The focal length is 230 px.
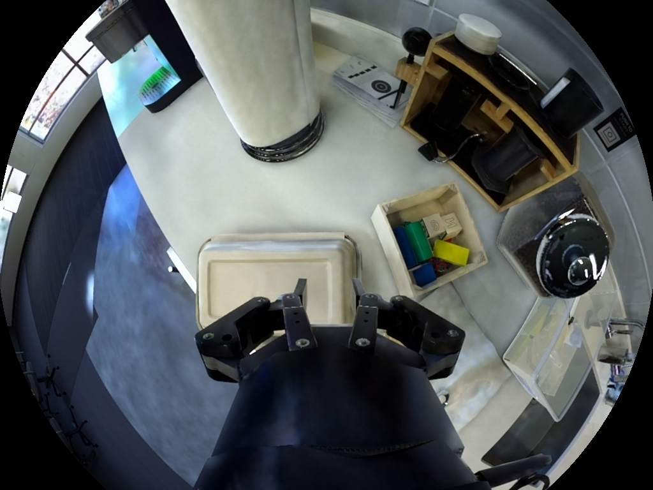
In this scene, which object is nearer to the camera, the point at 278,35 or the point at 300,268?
the point at 278,35

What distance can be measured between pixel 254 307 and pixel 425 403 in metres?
0.107

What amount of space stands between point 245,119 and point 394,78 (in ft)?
1.165

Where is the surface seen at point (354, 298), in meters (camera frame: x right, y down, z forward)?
(0.020, 0.039, 0.163)

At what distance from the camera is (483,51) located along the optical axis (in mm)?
171

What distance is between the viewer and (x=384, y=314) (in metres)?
0.137

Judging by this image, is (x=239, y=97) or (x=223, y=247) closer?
(x=239, y=97)

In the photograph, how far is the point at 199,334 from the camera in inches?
3.72

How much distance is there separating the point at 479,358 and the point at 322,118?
50.6cm

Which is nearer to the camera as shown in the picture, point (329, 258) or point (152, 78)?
point (329, 258)

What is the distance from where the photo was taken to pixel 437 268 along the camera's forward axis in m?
0.319

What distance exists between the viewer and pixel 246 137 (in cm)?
31.8

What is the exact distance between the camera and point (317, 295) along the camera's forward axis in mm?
264

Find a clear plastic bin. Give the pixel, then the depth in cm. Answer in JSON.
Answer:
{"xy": [535, 335], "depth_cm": 25.0}

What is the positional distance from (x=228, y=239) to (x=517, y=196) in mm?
471

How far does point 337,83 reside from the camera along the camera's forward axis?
1.331 feet

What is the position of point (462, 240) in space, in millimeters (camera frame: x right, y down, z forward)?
(218, -8, 318)

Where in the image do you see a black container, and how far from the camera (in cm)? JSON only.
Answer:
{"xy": [553, 124], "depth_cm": 15.5}

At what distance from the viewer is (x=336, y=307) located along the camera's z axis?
259 mm
